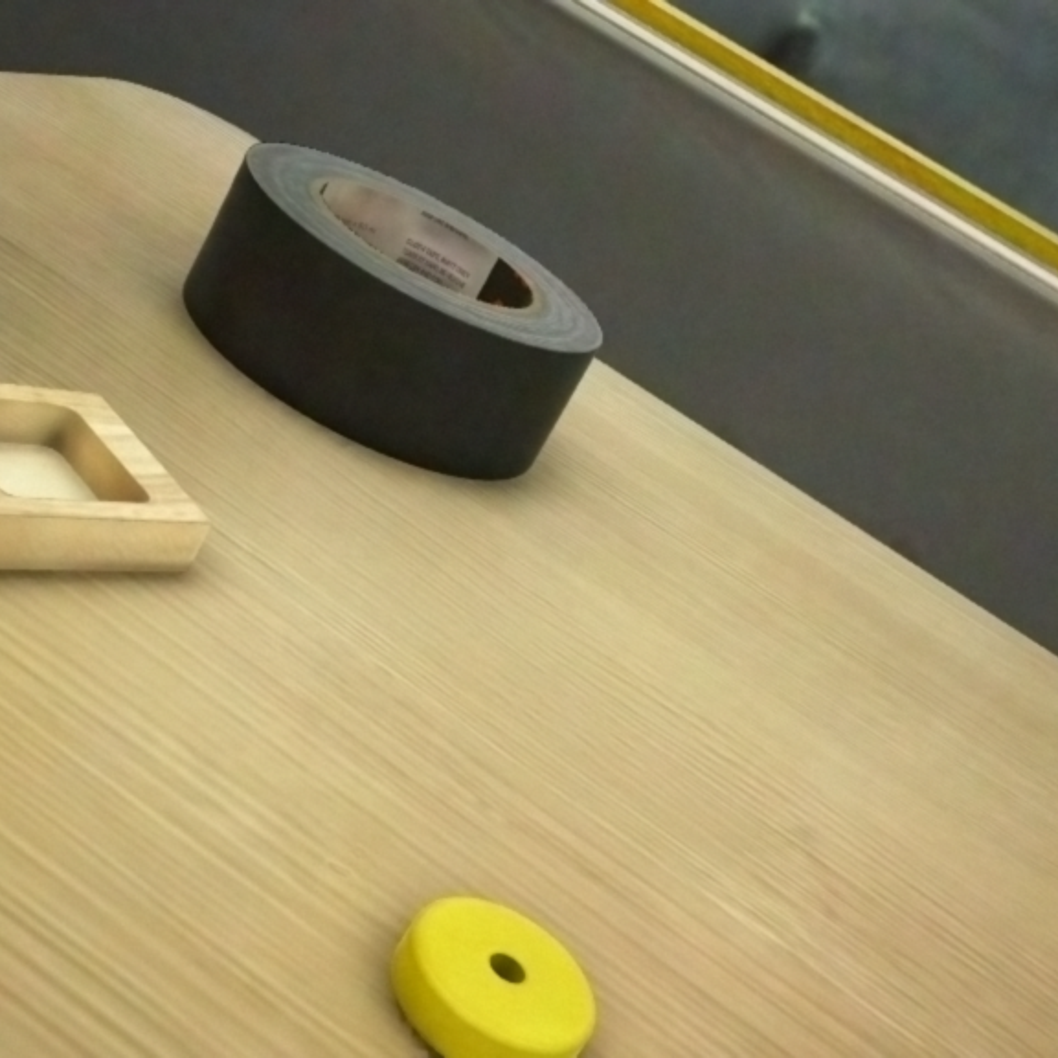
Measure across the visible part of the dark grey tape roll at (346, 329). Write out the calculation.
True size ≈ 12.1 cm
Edges: (211, 228), (566, 405)
Size in the image = √((566 − 211)² + (405 − 228)²) = 397 px
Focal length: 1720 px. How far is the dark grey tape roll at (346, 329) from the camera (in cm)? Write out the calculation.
Depth = focal length × true size / size in the image = 1720 × 12.1 / 397 = 52.4 cm
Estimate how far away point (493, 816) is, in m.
0.367
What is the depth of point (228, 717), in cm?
34.9
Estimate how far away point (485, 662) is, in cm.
42.7
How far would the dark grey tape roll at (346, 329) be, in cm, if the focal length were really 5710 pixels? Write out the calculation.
Depth = focal length × true size / size in the image = 5710 × 12.1 / 397 = 174.0 cm
